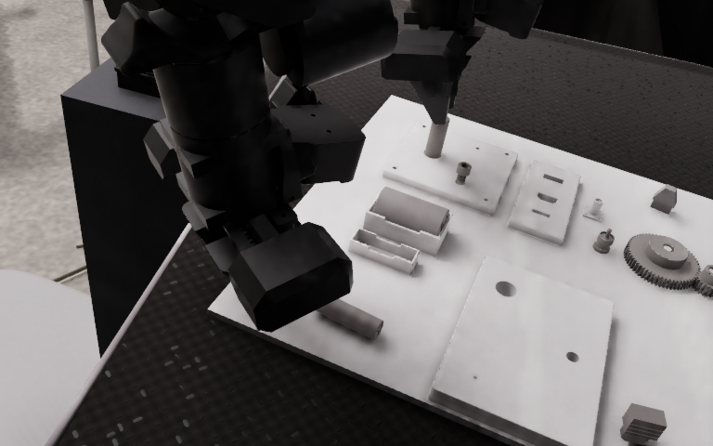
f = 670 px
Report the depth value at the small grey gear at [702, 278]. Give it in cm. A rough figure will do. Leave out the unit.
57

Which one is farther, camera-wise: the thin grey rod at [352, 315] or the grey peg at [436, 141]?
grey peg

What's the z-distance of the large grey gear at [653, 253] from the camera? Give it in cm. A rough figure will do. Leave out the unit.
58

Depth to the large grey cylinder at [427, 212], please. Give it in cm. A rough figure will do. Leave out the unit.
55

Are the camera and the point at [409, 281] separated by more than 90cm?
no

